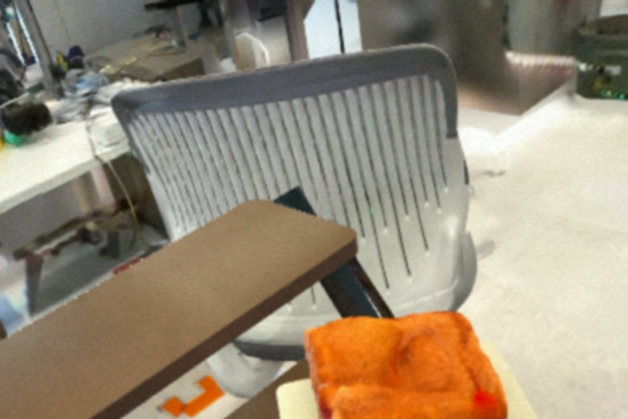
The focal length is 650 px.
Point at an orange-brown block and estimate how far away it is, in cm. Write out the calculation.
Pixel: (444, 386)
Opposite edges: (316, 403), (496, 371)
Apparent size = sqrt((496 - 316)**2 + (403 - 371)**2) = 183 px
Physical size ~ 9.7 cm
Depth = focal length * physical size / apparent size = 650 * 9.7 / 183 = 34.5 cm
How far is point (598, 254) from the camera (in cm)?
183.5
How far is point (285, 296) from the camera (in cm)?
50.3
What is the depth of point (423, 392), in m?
0.341
